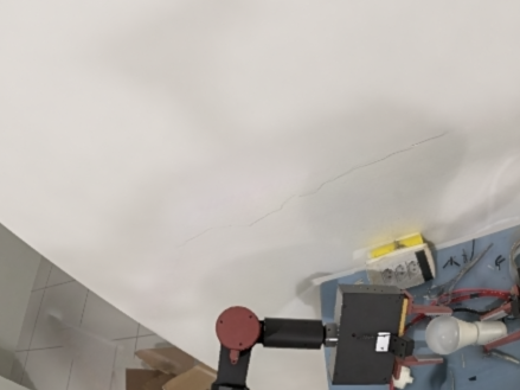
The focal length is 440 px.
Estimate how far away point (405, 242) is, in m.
0.748
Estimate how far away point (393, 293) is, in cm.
56.1
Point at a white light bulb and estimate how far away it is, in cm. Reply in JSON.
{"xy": [457, 333], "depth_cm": 56.1}
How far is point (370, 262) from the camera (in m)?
0.744
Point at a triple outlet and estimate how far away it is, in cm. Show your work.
Position in the image: (398, 264)
Edge pixels: (367, 274), (431, 254)
Apparent size = sqrt((431 - 367)^2 + (274 - 254)^2) = 67 px
Actual size: about 12.0 cm
Depth = focal length * actual size / apparent size = 440 * 12.0 / 67 = 78.8 cm
